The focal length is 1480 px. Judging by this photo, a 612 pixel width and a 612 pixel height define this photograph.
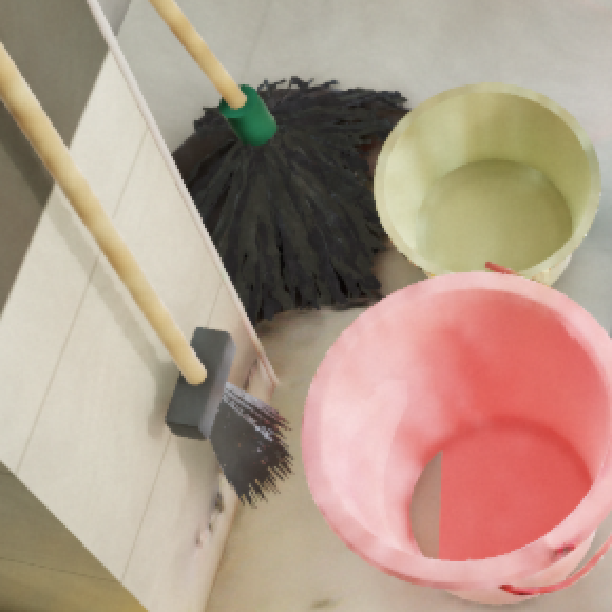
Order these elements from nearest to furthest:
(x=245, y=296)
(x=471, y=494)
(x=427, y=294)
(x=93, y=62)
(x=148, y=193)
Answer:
(x=93, y=62), (x=148, y=193), (x=427, y=294), (x=471, y=494), (x=245, y=296)

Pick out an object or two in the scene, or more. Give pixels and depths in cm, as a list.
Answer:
- broom (203, 361): 150.4 cm
- pink plastic bucket (537, 383): 171.5 cm
- olive tub (469, 188): 198.5 cm

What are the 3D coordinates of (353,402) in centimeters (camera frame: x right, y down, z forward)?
(5.3, 10.6, 163.9)

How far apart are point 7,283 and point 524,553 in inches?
23.02

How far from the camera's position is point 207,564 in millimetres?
1758

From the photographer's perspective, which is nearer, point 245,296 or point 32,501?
point 32,501

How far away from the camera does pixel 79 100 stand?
1246mm

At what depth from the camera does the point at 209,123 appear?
2.01 meters

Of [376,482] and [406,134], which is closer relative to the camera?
[376,482]

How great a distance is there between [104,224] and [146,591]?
0.51 m

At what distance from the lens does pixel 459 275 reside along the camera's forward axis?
1.61 m

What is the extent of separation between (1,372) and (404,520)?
719mm

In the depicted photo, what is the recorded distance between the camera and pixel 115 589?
5.060 ft

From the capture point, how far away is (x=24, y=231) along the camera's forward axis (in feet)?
3.91

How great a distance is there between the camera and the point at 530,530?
174.5 cm

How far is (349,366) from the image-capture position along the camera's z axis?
1.61m

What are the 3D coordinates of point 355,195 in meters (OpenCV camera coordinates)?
(0.065, -0.144, 1.924)

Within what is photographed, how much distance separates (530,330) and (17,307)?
0.64 m
